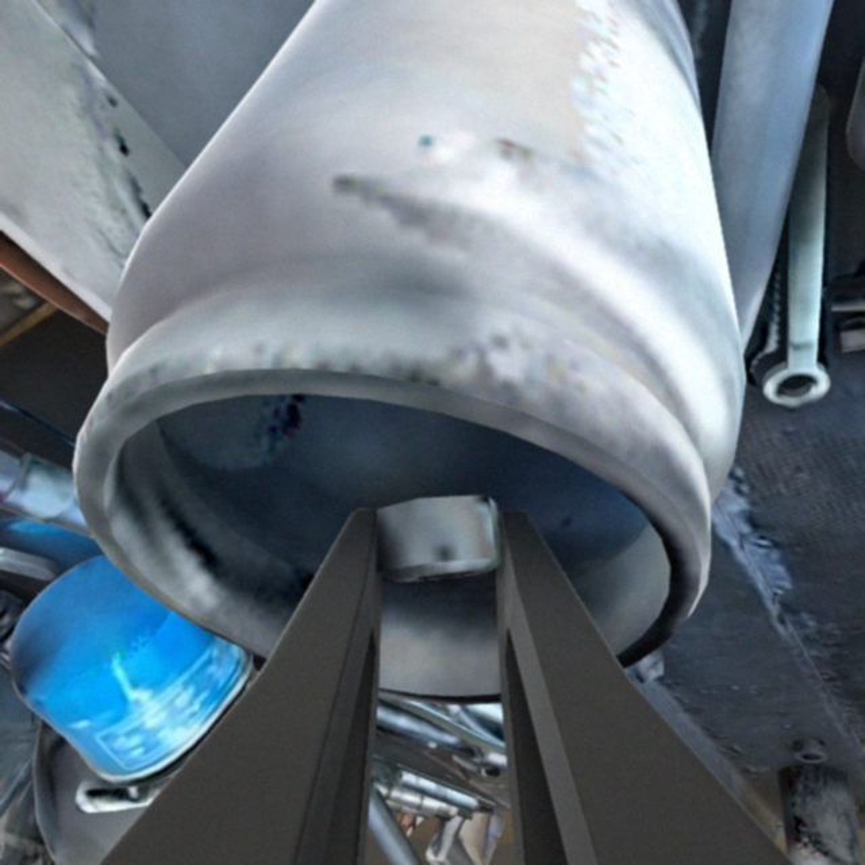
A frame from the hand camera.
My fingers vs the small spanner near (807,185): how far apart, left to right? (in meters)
Right by 0.081 meters
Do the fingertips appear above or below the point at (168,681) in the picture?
Above
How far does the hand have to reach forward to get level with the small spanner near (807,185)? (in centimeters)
9.0 centimeters
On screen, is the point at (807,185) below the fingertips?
No
